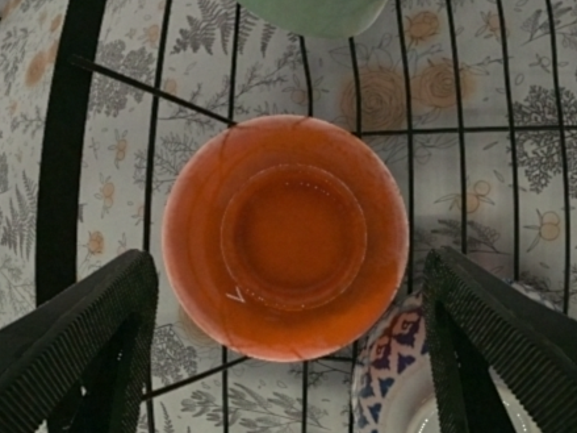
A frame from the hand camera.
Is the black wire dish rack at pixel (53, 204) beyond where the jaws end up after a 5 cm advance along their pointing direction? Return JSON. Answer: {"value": false}
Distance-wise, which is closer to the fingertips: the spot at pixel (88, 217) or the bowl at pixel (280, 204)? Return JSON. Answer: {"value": "bowl at pixel (280, 204)"}
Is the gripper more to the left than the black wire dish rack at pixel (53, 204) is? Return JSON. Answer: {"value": false}
